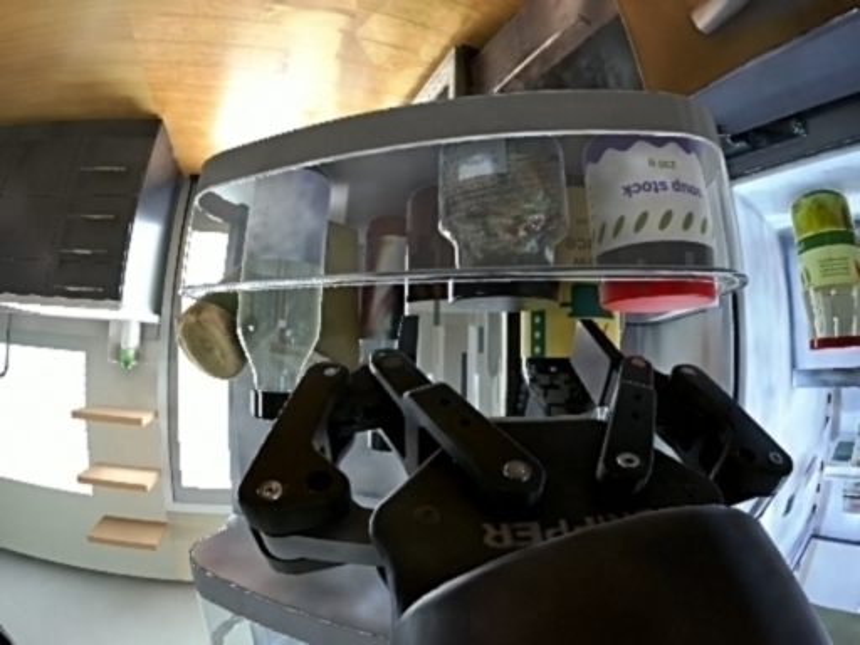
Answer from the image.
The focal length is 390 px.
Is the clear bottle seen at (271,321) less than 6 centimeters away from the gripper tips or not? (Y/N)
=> N.
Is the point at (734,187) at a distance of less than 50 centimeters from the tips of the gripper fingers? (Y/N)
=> Y.
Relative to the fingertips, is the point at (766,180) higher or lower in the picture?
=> Higher.
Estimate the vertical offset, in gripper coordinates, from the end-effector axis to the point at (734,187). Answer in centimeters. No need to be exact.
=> Up by 8 centimeters.
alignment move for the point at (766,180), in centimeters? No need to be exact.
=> Right by 29 centimeters; up by 9 centimeters.
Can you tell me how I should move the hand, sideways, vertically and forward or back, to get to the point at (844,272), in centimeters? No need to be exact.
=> Right by 35 centimeters; up by 3 centimeters; forward by 5 centimeters.
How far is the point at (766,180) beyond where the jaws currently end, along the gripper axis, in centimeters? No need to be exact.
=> 13 centimeters.
